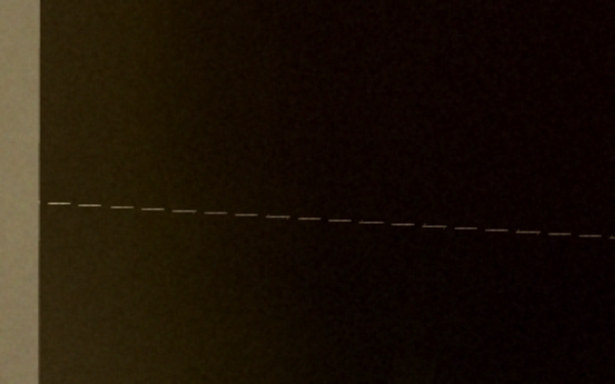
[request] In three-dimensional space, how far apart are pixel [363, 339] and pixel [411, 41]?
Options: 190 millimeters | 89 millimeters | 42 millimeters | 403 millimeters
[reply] 89 millimeters
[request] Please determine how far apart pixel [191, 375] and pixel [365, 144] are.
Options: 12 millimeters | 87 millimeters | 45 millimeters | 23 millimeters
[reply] 87 millimeters
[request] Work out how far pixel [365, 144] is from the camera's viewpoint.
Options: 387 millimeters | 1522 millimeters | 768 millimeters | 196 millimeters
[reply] 768 millimeters
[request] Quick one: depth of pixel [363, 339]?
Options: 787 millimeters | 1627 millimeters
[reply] 787 millimeters
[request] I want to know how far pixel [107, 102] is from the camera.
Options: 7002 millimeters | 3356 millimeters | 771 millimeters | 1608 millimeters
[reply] 771 millimeters
